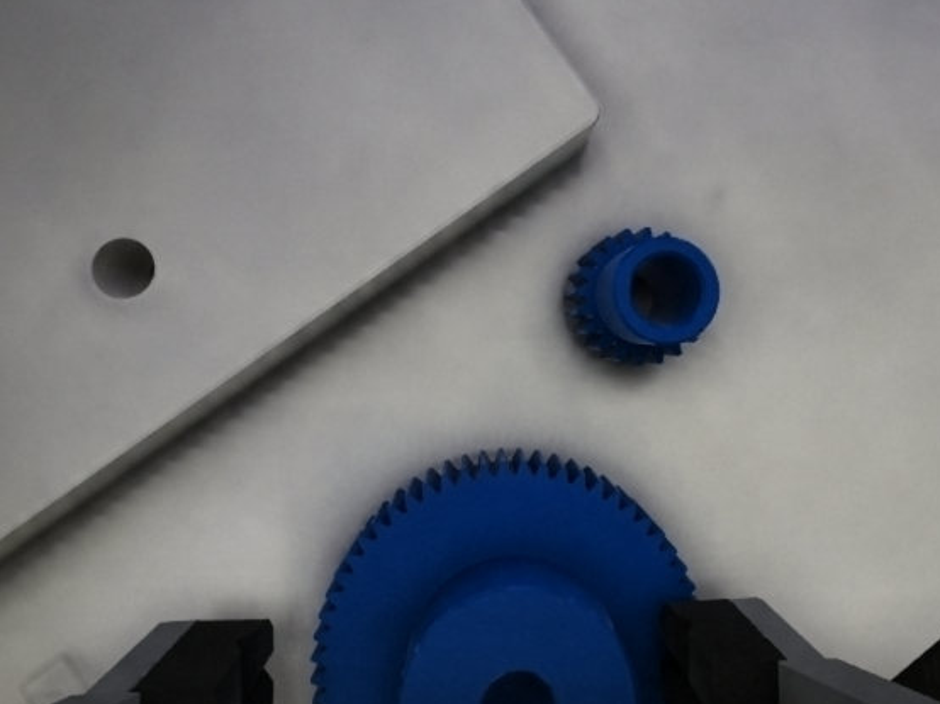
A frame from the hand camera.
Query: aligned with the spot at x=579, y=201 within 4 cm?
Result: No
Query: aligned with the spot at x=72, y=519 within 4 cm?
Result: No
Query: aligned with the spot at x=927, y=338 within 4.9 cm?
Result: No
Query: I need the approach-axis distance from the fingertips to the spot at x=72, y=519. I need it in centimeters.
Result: 1.2 cm
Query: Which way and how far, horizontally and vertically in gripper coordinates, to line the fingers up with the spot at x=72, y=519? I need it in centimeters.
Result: Left by 6.8 cm, up by 1.7 cm
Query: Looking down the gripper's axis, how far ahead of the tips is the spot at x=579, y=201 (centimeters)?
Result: 1.2 cm
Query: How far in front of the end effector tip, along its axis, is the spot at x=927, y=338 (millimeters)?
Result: 11 mm
